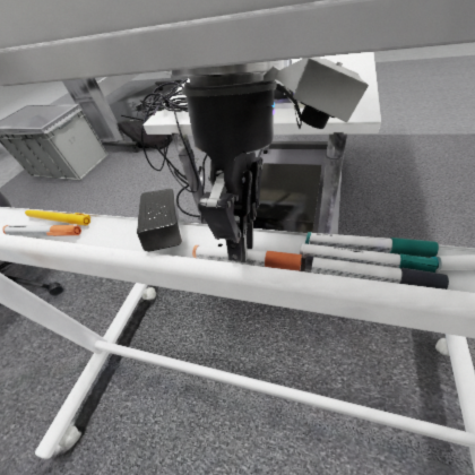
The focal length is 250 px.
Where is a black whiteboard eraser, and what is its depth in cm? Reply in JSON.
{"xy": [163, 206], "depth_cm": 34.9}
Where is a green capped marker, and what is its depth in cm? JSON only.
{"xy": [360, 258], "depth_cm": 27.6}
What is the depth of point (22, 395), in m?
1.040
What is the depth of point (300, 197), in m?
1.341
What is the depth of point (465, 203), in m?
1.349
